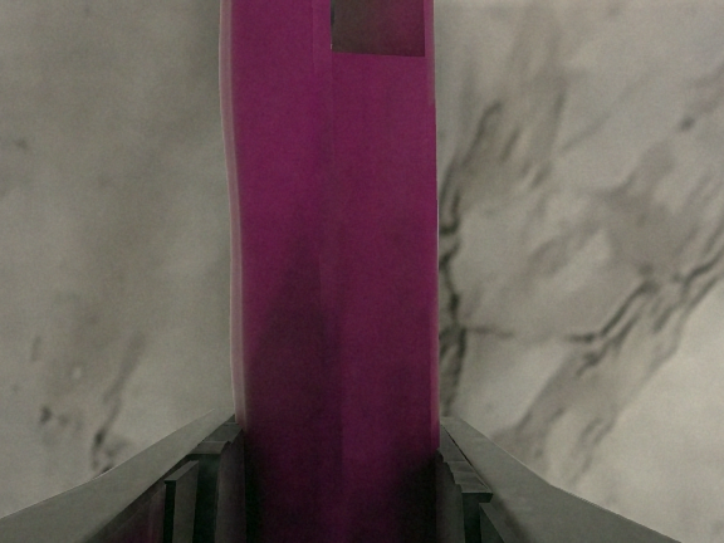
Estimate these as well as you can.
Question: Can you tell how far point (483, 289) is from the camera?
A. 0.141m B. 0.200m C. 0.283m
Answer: A.

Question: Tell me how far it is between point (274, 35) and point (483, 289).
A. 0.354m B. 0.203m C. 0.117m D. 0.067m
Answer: D.

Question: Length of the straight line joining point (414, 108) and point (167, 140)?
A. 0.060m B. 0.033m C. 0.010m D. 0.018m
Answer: A.

